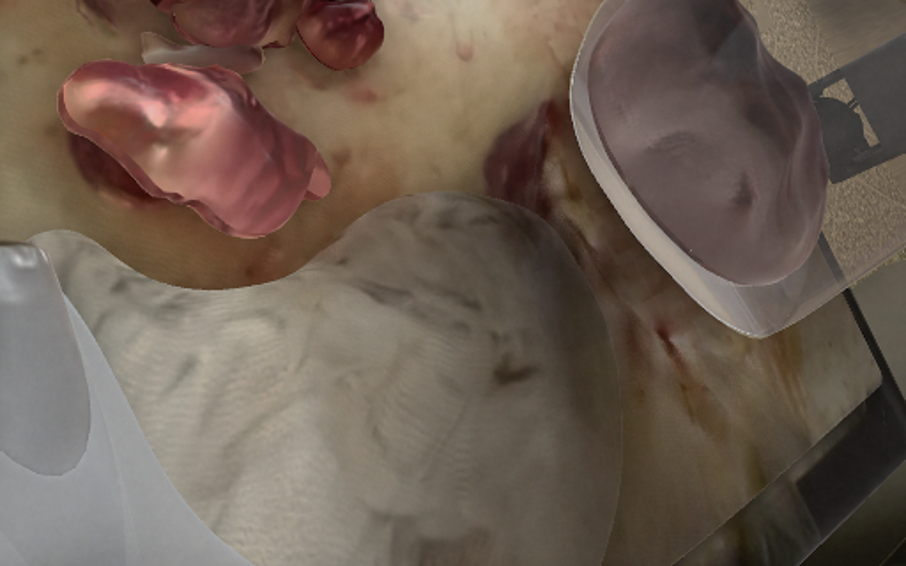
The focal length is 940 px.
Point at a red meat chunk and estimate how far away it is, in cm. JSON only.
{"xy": [261, 160], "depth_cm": 38.0}
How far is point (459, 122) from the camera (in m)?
0.480
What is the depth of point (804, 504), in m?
0.567
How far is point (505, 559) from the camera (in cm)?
40.3
